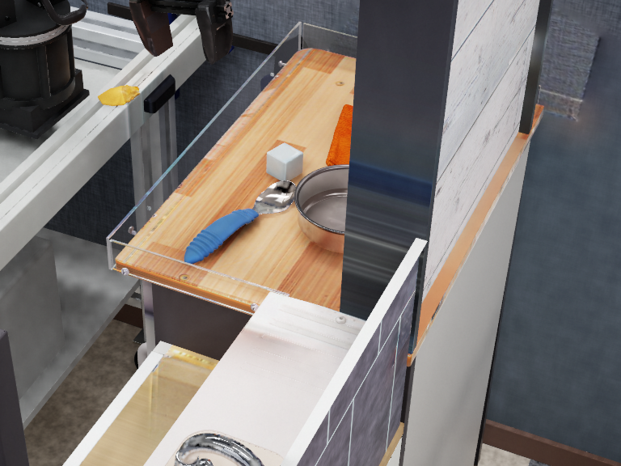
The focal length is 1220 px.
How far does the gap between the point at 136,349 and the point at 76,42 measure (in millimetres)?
508

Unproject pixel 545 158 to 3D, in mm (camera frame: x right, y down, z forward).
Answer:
(252, -80, 1310)

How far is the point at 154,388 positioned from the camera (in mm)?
1021

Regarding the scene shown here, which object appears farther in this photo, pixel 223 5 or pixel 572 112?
pixel 572 112

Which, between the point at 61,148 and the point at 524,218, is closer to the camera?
the point at 61,148

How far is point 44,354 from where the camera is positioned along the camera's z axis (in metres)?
1.38

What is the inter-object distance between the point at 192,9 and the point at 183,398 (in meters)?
0.32

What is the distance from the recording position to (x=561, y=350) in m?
1.45

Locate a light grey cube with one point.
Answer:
(280,158)

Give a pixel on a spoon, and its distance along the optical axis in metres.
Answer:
[273,203], 1.094 metres

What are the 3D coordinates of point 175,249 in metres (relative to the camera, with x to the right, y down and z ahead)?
(-0.115, 0.014, 1.040)

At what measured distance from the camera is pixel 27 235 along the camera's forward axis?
3.589ft

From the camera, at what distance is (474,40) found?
90.5 cm

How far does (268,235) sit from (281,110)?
20.1 cm

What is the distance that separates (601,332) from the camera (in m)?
1.41

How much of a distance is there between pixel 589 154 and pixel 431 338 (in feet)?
1.24

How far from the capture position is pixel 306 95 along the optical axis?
4.069 ft

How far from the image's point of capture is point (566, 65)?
1237 mm

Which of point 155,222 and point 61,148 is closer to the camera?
point 155,222
